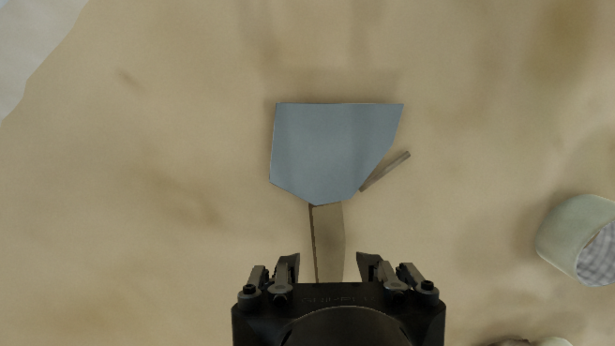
Prompt: How far would the fingers have to move in a straight line to touch the point at [385, 169]?
Response: Approx. 8.8 cm

Prompt: Fingertips to the pale grey tape roll at [596, 262]: how far?
Response: Approx. 29.0 cm

Prompt: Measure how far the point at [341, 224] sits above or below the gripper's centerline in the wrist view.
Response: 2.5 cm up

Prompt: Which way is the point at [341, 224] from the gripper, left or right?
Response: Right

